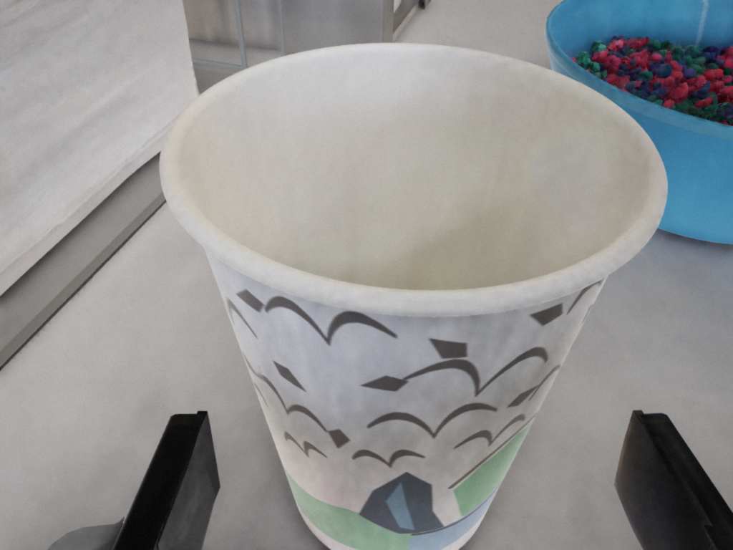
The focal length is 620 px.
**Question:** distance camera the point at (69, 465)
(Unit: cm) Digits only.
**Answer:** 19.0

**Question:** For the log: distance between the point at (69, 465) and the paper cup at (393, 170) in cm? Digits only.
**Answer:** 13.3

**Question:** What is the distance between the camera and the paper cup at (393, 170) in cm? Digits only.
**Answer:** 16.2

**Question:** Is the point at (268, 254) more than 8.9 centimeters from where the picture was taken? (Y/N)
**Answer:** Y

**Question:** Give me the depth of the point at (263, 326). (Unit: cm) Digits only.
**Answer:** 10.3

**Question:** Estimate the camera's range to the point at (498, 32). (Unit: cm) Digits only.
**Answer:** 45.9

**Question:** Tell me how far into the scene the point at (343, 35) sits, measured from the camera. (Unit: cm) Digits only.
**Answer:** 40.5

